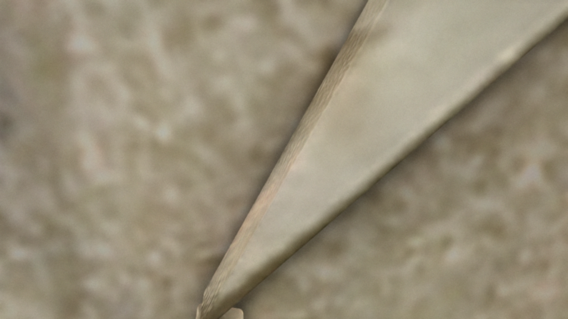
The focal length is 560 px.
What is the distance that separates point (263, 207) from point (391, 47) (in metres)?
0.033

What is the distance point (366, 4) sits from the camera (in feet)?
0.305

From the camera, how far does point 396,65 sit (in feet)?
0.276

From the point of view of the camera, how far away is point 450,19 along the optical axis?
82 millimetres

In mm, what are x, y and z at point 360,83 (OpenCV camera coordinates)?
(11, -11, 85)

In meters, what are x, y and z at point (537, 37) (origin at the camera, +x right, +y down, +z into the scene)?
(0.038, -0.018, 0.084)

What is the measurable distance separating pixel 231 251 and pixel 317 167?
0.025m

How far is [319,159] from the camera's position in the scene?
0.288 feet

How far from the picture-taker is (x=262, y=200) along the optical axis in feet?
0.317

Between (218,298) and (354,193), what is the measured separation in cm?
2.9

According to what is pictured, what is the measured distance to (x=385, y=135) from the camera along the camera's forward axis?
0.087m

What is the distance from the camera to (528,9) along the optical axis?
83 mm

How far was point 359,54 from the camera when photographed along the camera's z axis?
0.083m
